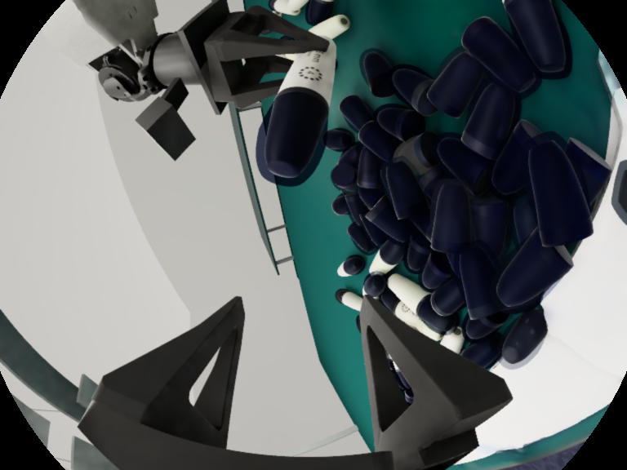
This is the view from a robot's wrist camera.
- Could you check which is nearer to the camera, pixel (197,401) or pixel (295,215)?
- pixel (197,401)
- dist pixel (295,215) to pixel (301,467)?
- 36.7in
- please estimate depth for pixel (135,97)
- 6.3in
- Kindly provide the distance between pixel (320,445) and pixel (135,97).
- 80.3in
- Estimate the distance between the camera and pixel (320,445).
- 49.6in
